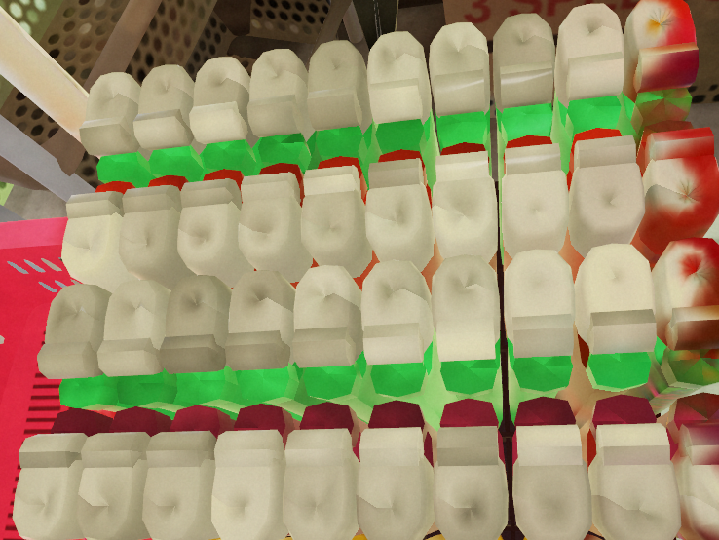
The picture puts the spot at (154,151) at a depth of thirteen centimetres.
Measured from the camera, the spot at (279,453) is ten centimetres away.
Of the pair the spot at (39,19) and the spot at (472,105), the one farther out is the spot at (39,19).
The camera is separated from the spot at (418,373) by ten centimetres.
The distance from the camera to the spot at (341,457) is nine centimetres.
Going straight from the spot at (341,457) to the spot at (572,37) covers nine centimetres.
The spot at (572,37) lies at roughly eleven centimetres from the camera.
